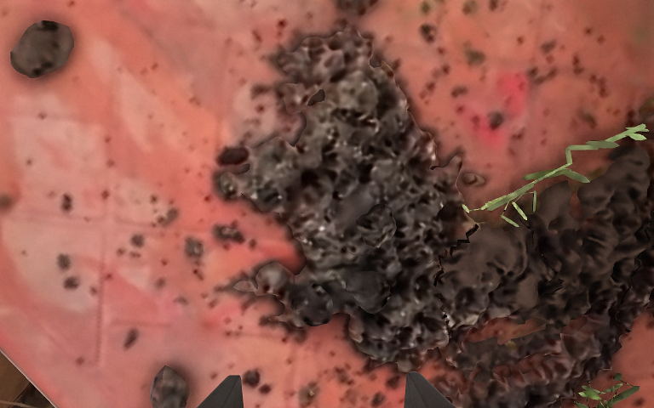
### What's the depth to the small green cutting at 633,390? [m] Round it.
0.19

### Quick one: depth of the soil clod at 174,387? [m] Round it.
0.18

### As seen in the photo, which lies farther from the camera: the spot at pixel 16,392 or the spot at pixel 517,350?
spot at pixel 16,392

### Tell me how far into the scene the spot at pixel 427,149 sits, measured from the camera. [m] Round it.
0.17

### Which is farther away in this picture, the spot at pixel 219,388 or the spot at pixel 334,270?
spot at pixel 334,270

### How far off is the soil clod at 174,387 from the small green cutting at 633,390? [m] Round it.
0.22

